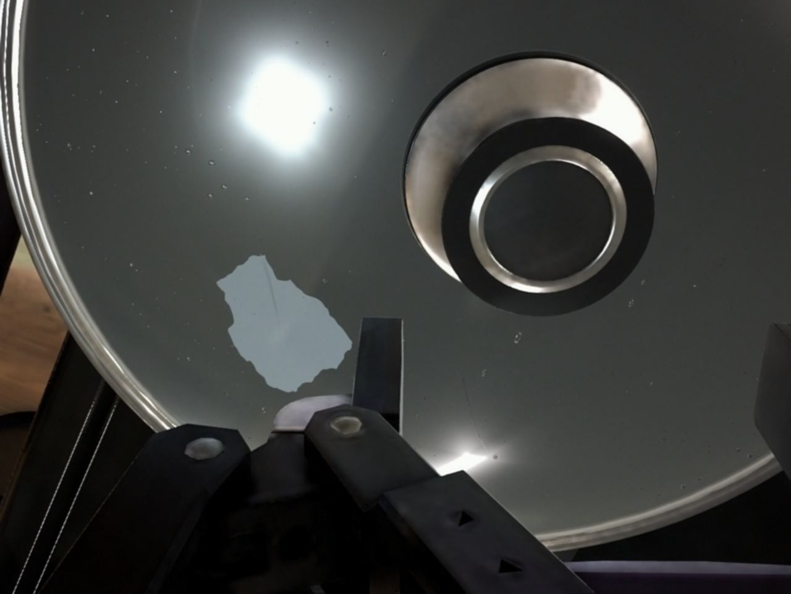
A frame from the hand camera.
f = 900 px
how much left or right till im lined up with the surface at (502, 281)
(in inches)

left 0.5 in

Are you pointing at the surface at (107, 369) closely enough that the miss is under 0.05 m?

no

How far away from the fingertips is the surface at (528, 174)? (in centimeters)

around 4.0 cm

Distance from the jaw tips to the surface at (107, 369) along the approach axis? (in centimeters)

around 7.1 cm

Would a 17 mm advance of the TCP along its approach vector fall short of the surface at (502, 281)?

yes

